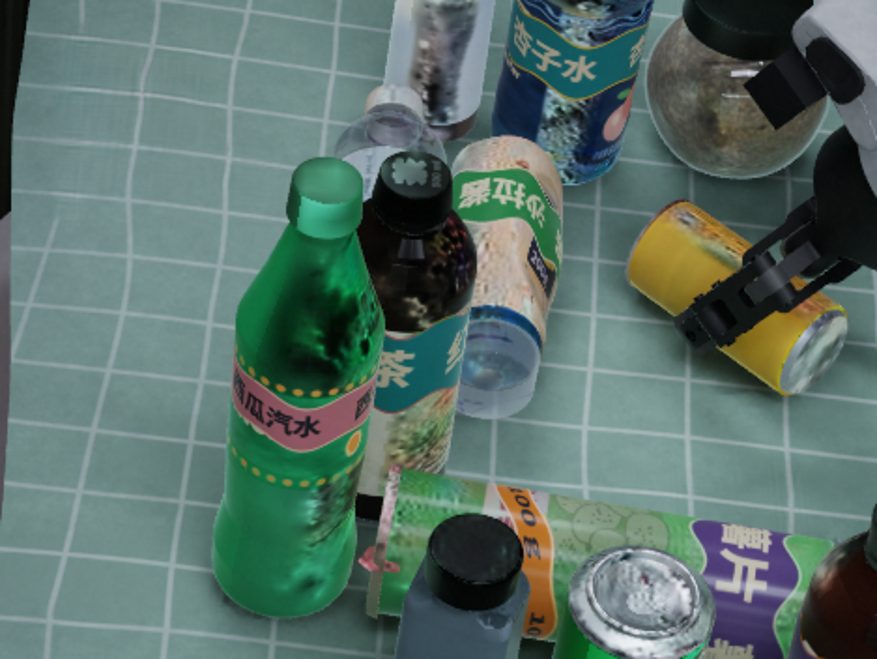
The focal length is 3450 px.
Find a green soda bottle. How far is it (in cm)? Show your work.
Pixel: (285, 457)
Endpoints: (228, 414), (368, 429)
Size in the image = √((368 - 228)² + (429 - 414)²) = 141 px
True size ≈ 5.8 cm
Depth = focal length · true size / size in the image = 3450 · 5.8 / 141 = 141.9 cm
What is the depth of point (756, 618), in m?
1.473
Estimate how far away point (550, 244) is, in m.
1.637
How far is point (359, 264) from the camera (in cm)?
138.4
